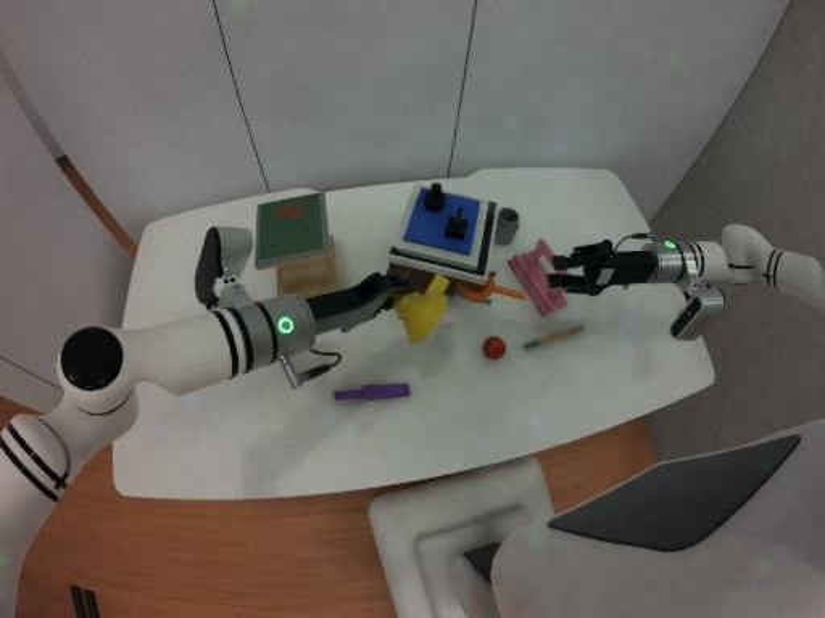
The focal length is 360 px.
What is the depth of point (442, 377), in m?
0.555
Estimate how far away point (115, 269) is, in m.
0.612
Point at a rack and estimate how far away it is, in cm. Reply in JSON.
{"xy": [524, 269], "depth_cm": 62.9}
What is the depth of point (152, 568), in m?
0.879
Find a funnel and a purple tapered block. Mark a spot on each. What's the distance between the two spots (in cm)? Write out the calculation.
Funnel: pixel (421, 316), depth: about 41.6 cm
Purple tapered block: pixel (395, 391), depth: about 53.0 cm
Offset in the image plane: about 12.1 cm
Depth offset = 53.0 - 41.6 = 11.4 cm
Total distance = sqrt(offset in the image plane^2 + depth offset^2) = sqrt(12.1^2 + 11.4^2) = 16.6 cm
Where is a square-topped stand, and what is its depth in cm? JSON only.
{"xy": [310, 282], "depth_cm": 58.5}
